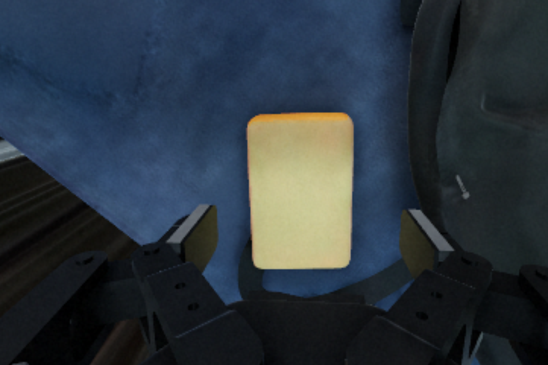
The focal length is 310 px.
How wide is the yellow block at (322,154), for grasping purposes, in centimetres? 6.9
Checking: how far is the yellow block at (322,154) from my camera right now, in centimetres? 19.9
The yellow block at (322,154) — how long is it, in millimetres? 109
